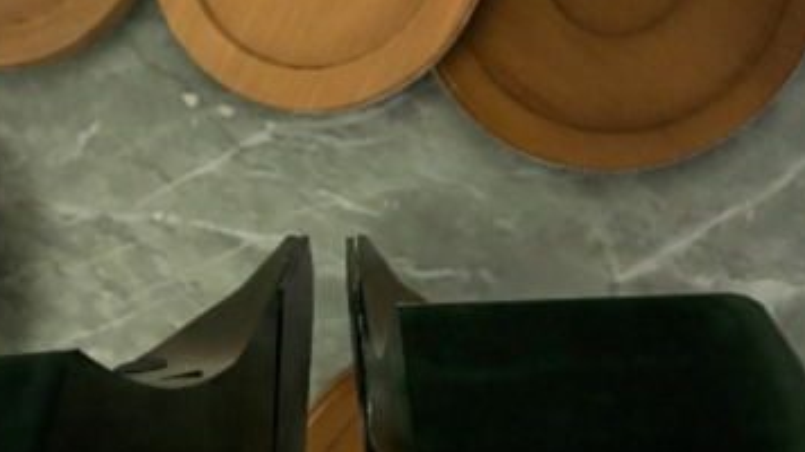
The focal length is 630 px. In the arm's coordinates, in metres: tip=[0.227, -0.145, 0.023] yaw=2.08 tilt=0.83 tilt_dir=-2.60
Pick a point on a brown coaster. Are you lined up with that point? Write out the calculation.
Brown coaster: at (659, 55)
Going straight down, the gripper lands at: (340, 202)
Gap right in the image ≈ 0.088 m
Gap up in the image ≈ 0.036 m
Image right, in the arm's axes = (cos(yaw), sin(yaw)) = (cos(2.08), sin(2.08)) = (-0.487, 0.873)
Image up, in the arm's axes = (-sin(yaw), cos(yaw)) = (-0.873, -0.487)
Move = gap right × image right + gap up × image up = 0.088 × (-0.487, 0.873) + 0.036 × (-0.873, -0.487) = (-0.074, 0.059) m
Goal = tip + move = (0.227, -0.145) + (-0.074, 0.059) = (0.153, -0.086) m
Distance to move = √((-0.074)² + 0.059²) = 0.095 m
Lined up (within 0.02 m)? 0.095 ≥ 0.02, so no
